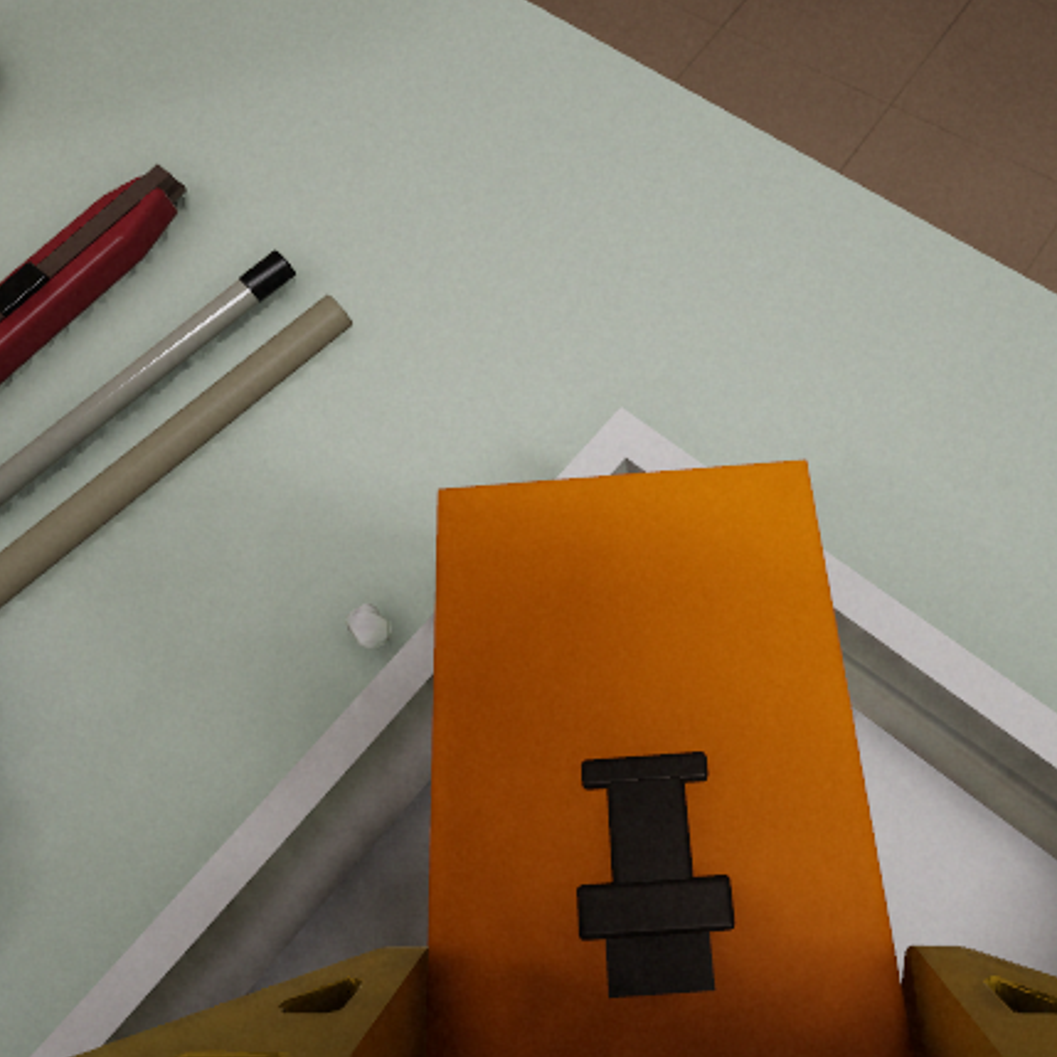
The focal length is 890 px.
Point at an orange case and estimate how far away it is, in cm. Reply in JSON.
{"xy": [644, 816], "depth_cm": 8.9}
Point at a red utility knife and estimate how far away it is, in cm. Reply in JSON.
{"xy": [65, 259], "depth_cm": 26.1}
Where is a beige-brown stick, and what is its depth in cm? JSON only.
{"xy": [237, 392], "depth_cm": 24.6}
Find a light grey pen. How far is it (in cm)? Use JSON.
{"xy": [227, 301], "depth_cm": 25.7}
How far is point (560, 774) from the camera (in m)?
0.092
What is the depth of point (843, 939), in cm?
8.4
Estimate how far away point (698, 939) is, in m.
0.085
